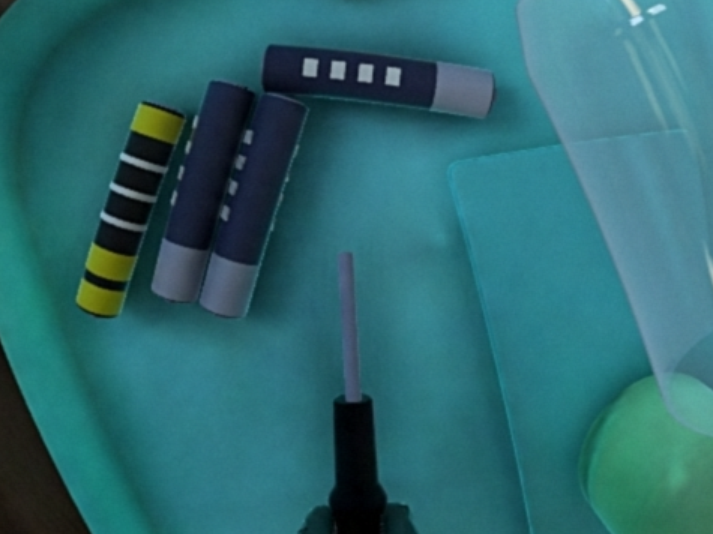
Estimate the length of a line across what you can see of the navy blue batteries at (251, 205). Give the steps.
True size ≈ 4.3 cm
Opposite edges: (217, 316), (285, 97)
Size in pixels = √((285 − 217)² + (316 − 97)²) = 229 px
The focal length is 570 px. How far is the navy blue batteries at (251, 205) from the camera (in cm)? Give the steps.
Depth = focal length × true size ÷ size in pixels = 570 × 4.3 ÷ 229 = 10.7 cm
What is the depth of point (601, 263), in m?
0.113
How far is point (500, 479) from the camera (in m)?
0.131
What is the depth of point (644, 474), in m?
0.100
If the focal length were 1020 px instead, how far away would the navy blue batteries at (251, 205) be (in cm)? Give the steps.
Depth = focal length × true size ÷ size in pixels = 1020 × 4.3 ÷ 229 = 19.2 cm
